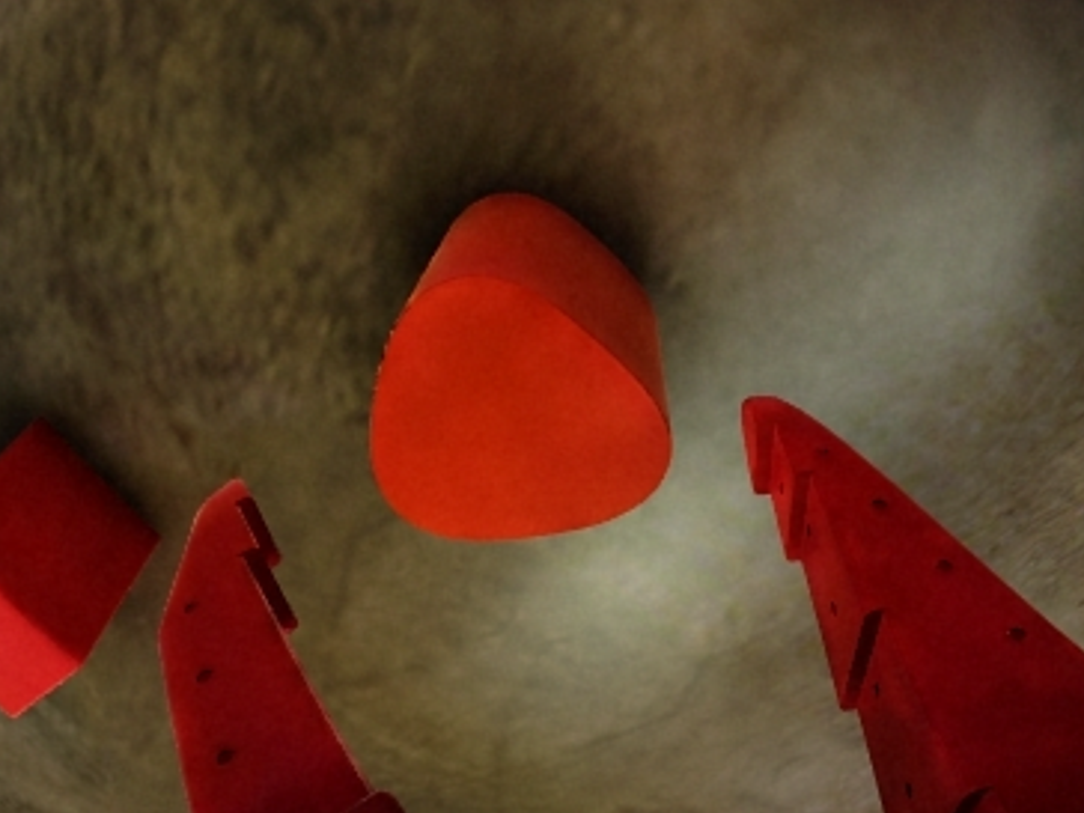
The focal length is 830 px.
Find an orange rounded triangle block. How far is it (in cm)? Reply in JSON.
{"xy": [561, 355], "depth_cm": 9.3}
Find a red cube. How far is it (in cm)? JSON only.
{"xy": [52, 582], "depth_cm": 11.7}
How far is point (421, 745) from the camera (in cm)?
17.3
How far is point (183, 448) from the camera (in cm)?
13.9
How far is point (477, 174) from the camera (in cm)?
12.0
